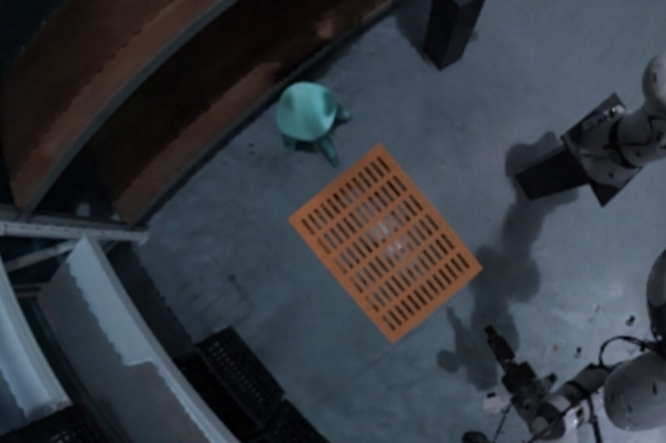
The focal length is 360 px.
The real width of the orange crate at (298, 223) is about 460 millimetres.
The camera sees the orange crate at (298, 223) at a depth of 1000 millimetres.
